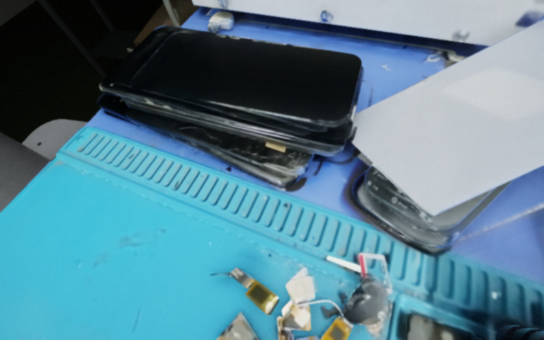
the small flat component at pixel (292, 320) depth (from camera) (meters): 0.092
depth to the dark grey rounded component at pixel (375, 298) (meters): 0.090
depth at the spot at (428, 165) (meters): 0.093
